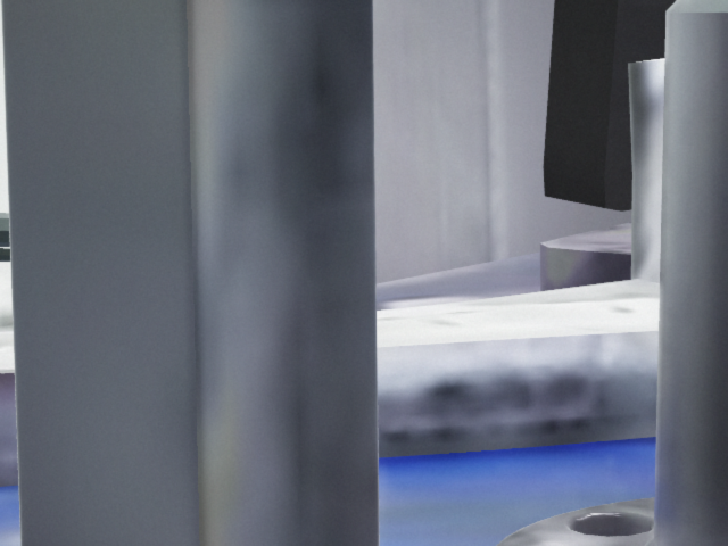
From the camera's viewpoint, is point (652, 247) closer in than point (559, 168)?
Yes.

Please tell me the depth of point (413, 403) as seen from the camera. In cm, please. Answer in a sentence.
It's about 48.0 centimetres away.

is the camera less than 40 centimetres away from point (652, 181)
No.

